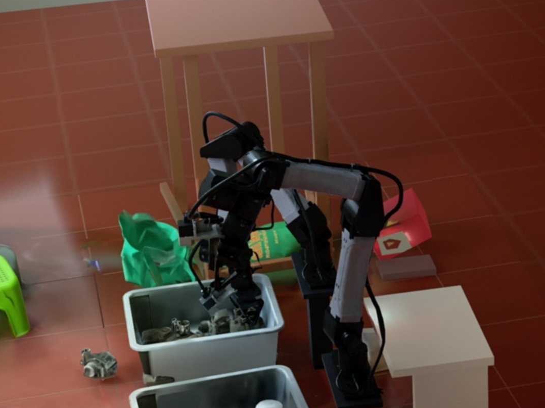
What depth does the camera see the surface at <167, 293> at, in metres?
4.07
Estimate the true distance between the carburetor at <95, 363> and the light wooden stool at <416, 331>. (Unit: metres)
0.82
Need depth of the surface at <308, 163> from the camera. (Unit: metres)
3.14
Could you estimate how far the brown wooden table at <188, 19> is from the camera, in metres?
4.10
